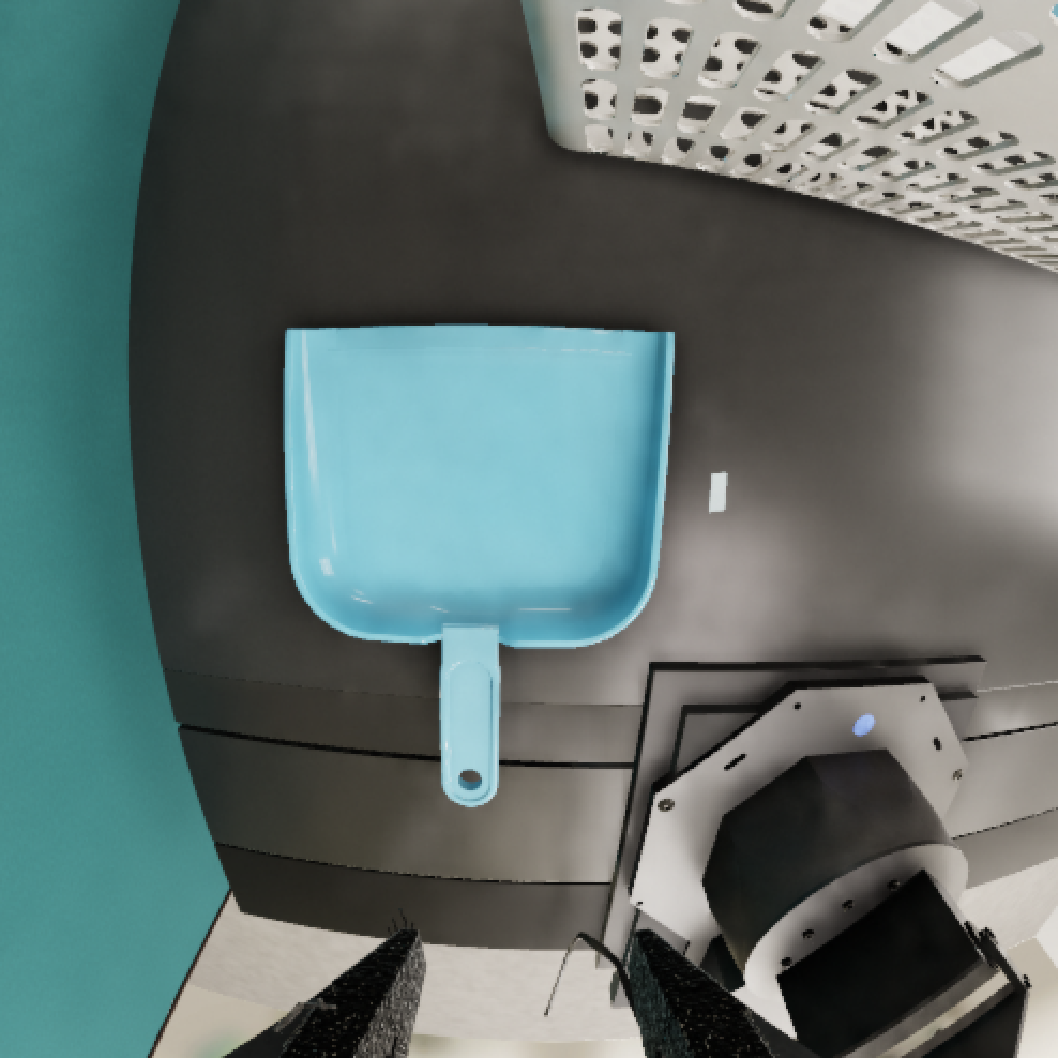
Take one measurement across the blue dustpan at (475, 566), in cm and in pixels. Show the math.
Real size ≈ 14.6 cm
Opposite edges: (291, 566), (656, 566)
Apparent size = 656 − 291 = 365 px
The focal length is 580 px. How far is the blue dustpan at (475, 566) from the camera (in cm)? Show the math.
Distance from the camera = focal length × real size / apparent size = 580 × 14.6 / 365 = 23.2 cm
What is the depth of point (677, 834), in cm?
27.0
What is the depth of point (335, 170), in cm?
19.9
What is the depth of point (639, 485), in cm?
22.5
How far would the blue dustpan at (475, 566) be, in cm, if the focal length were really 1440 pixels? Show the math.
Distance from the camera = focal length × real size / apparent size = 1440 × 14.6 / 365 = 57.6 cm
